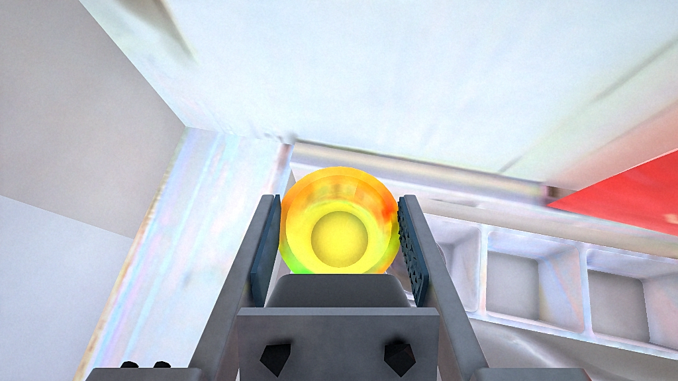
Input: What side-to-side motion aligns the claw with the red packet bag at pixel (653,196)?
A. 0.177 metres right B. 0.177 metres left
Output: A
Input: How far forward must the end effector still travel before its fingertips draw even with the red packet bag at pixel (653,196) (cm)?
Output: 1.5 centimetres
